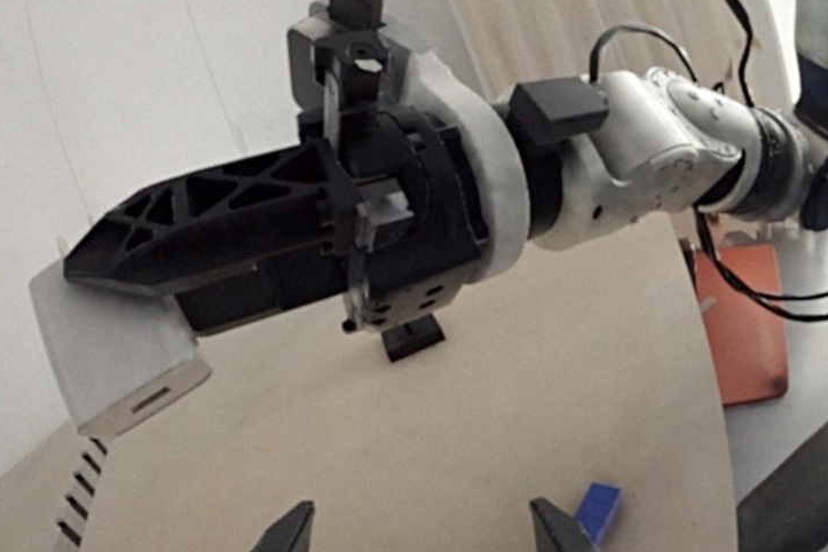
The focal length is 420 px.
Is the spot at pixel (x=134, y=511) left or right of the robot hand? Left
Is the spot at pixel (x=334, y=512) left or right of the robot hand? Left
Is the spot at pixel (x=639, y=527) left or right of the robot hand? Right
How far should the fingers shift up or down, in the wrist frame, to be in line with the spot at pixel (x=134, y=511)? 8.1 inches down
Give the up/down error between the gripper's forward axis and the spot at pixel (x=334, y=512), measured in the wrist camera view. 5.3 inches down
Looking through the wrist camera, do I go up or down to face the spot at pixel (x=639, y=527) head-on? Down
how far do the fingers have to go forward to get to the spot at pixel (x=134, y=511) 4.3 inches
